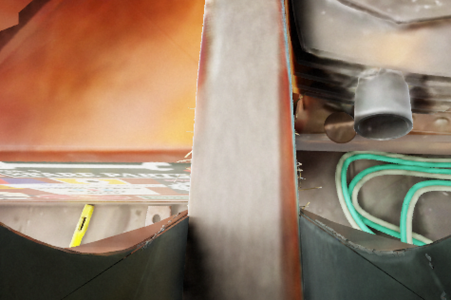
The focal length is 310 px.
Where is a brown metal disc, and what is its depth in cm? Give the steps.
Position in the image: (332, 124)
Edges: (340, 112), (340, 143)
Apparent span = 143 - 112 = 31 px
Actual span ≈ 2.6 cm
Distance from the camera = focal length · actual span / apparent span = 310 · 2.6 / 31 = 26.0 cm
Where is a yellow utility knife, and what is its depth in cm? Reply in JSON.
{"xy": [76, 241], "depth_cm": 33.7}
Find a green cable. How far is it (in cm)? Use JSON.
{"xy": [409, 160], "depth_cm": 38.3}
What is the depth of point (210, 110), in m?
0.116
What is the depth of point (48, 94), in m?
0.158
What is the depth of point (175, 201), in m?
0.338
